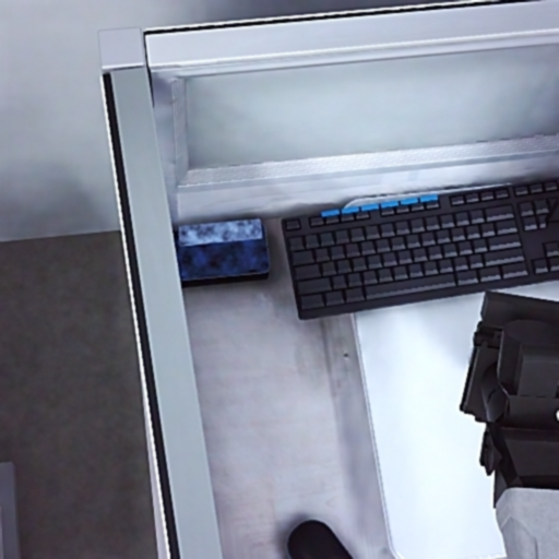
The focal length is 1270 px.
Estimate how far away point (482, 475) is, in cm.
146.1
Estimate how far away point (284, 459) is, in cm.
150.7
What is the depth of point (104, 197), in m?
2.239
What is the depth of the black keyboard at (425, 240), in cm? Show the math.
Physical size: about 13.1 cm
Opposite edges: (419, 197), (435, 300)
Size in the image = sqrt((435 - 419)^2 + (300 - 197)^2) = 104 px
Distance from the camera = focal length * physical size / size in the image = 1270 * 13.1 / 104 = 160.0 cm
